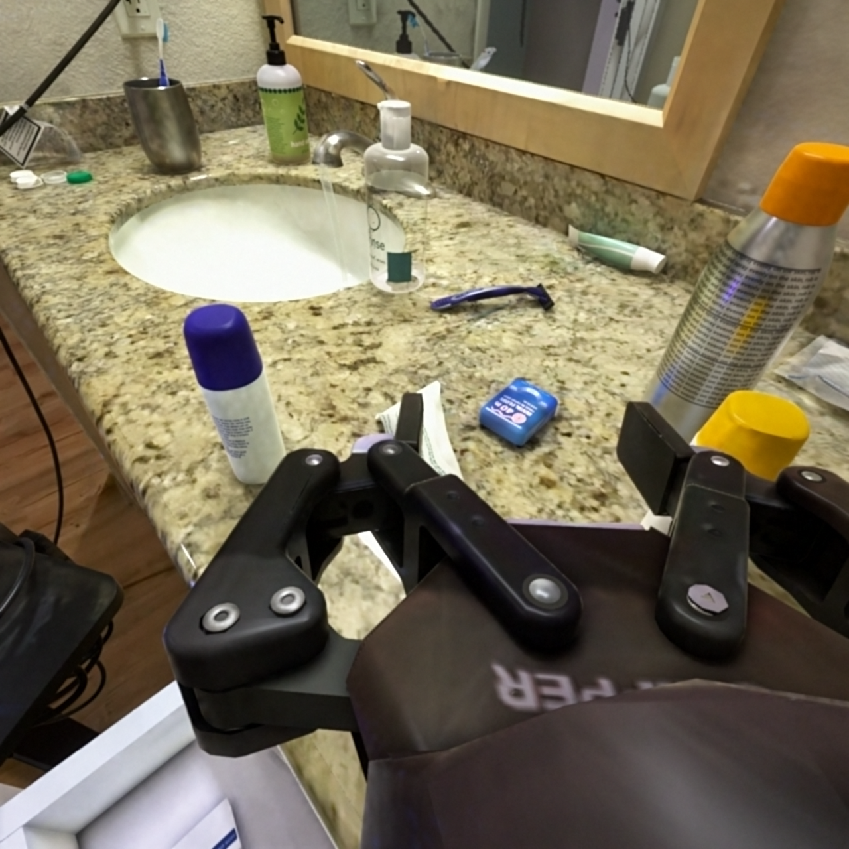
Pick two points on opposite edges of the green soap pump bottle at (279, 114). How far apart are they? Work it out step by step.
Physical size ≈ 6.5 cm
Opposite edges: (264, 117), (305, 110)
Apparent size = √((305 - 264)² + (117 - 110)²) = 42 px
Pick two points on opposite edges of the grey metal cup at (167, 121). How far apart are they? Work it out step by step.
Physical size ≈ 8.6 cm
Opposite edges: (136, 132), (192, 114)
Apparent size = √((192 - 136)² + (132 - 114)²) = 59 px
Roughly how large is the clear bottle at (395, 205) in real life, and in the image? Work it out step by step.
Physical size ≈ 12.7 cm
Opposite edges: (395, 150), (395, 293)
Apparent size = 293 - 150 = 143 px
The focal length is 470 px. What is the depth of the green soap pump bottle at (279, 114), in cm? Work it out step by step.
Distance from the camera = focal length · physical size / apparent size = 470 · 6.5 / 42 = 72.7 cm
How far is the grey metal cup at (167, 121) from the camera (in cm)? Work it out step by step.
Distance from the camera = focal length · physical size / apparent size = 470 · 8.6 / 59 = 68.5 cm
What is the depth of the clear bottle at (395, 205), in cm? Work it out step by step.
Distance from the camera = focal length · physical size / apparent size = 470 · 12.7 / 143 = 41.7 cm
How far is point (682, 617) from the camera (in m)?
0.07
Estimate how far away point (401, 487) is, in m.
0.10
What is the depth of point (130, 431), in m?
0.34
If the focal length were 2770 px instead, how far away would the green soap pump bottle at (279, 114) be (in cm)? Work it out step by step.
Distance from the camera = focal length · physical size / apparent size = 2770 · 6.5 / 42 = 428.7 cm
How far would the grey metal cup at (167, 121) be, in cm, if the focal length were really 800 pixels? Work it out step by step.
Distance from the camera = focal length · physical size / apparent size = 800 · 8.6 / 59 = 116.6 cm
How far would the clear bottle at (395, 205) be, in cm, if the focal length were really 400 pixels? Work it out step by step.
Distance from the camera = focal length · physical size / apparent size = 400 · 12.7 / 143 = 35.5 cm
